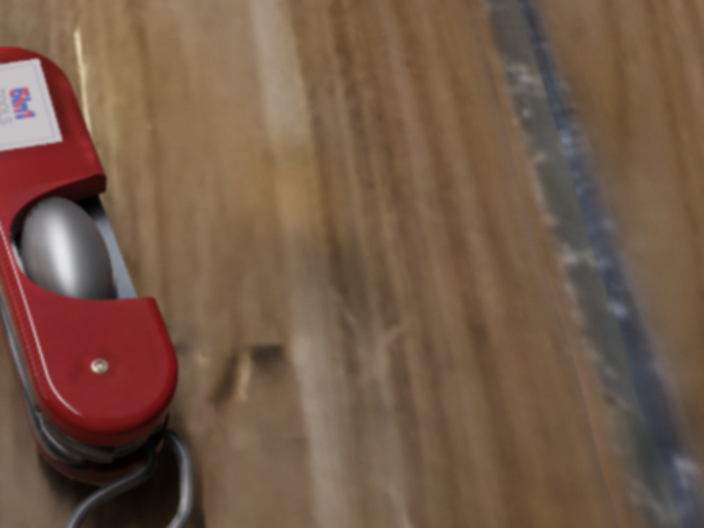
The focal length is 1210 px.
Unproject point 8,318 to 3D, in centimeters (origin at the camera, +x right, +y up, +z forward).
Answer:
(-7.8, -1.2, 26.9)

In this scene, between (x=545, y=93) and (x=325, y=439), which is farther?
(x=545, y=93)

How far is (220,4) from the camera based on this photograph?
14.43 inches

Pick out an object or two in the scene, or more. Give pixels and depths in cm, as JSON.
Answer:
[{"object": "red swiss knife", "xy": [92, 378], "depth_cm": 25.4}]

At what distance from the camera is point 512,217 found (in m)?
0.348

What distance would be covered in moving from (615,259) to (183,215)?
0.122m

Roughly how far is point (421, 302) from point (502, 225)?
38 millimetres

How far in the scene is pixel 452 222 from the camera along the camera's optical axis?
342 millimetres

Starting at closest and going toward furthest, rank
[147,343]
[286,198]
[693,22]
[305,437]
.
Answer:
[147,343] → [305,437] → [286,198] → [693,22]

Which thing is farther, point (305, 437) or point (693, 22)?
point (693, 22)

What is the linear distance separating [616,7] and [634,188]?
0.074 meters

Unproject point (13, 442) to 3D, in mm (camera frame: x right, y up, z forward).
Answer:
(-79, -42, 279)

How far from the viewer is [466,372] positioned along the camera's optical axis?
31.8 centimetres

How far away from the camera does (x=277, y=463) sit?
29.2 centimetres

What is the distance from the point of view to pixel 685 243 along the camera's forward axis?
35.7cm

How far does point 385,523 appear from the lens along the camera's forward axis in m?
0.291

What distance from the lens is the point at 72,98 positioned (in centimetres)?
29.9

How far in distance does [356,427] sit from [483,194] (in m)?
0.085
